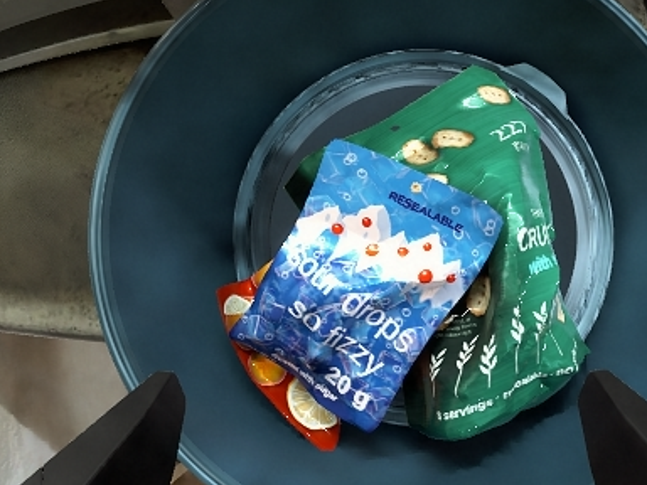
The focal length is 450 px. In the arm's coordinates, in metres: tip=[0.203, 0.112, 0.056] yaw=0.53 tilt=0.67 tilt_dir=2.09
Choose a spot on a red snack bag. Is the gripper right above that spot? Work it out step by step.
Red snack bag: at (258, 369)
Going straight down, the gripper lands at: (376, 351)
Error right in the picture ≈ -0.058 m
Error up in the picture ≈ -0.012 m
Picture right, in the arm's axes = (cos(yaw), sin(yaw)) = (cos(0.53), sin(0.53)) = (0.863, 0.506)
Picture up, in the arm's axes = (-sin(yaw), cos(yaw)) = (-0.506, 0.863)
Move = error right × picture right + error up × picture up = -0.058 × (0.863, 0.506) + (-0.012) × (-0.506, 0.863) = (-0.044, -0.040) m
Target = tip + move = (0.203, 0.112) + (-0.044, -0.040) = (0.159, 0.072) m
Distance to move = √((-0.044)² + (-0.040)²) = 0.059 m
Lined up (within 0.02 m)? 0.059 ≥ 0.02, so no
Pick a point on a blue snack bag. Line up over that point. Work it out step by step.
Blue snack bag: at (358, 290)
Going straight down, the gripper lands at: (376, 351)
Error right in the picture ≈ -0.009 m
Error up in the picture ≈ 0.027 m
Picture right, in the arm's axes = (cos(yaw), sin(yaw)) = (cos(0.53), sin(0.53)) = (0.863, 0.506)
Picture up, in the arm's axes = (-sin(yaw), cos(yaw)) = (-0.506, 0.863)
Move = error right × picture right + error up × picture up = -0.009 × (0.863, 0.506) + 0.027 × (-0.506, 0.863) = (-0.021, 0.019) m
Target = tip + move = (0.203, 0.112) + (-0.021, 0.019) = (0.182, 0.131) m
Distance to move = √((-0.021)² + 0.019²) = 0.028 m
Already lined up (within 0.02 m)? 0.028 ≥ 0.02, so no
